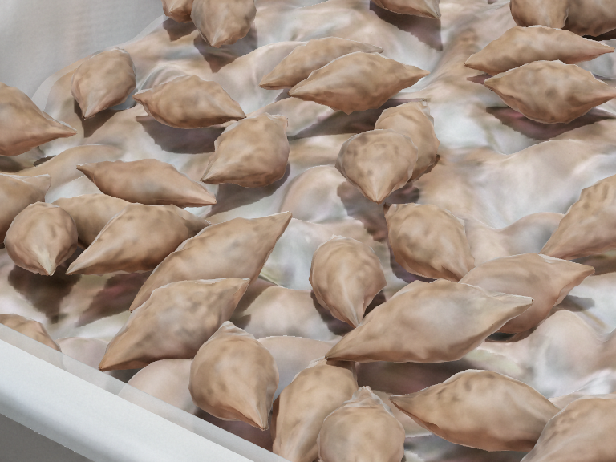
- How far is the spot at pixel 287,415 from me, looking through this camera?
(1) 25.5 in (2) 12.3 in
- (1)
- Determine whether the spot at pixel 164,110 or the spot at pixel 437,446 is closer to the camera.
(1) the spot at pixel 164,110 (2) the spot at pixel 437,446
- (2)
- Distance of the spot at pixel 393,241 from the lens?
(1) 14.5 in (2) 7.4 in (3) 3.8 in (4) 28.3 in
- (4)
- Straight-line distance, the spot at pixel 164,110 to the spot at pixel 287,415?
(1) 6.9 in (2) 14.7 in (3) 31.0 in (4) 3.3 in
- (1)
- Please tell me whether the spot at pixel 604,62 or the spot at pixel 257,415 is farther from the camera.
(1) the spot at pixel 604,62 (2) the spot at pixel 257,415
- (1)
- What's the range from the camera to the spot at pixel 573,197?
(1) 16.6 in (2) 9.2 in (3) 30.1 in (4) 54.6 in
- (3)
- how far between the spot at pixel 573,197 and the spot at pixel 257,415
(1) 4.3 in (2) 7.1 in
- (2)
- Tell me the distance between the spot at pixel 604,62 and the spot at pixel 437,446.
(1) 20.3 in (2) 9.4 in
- (2)
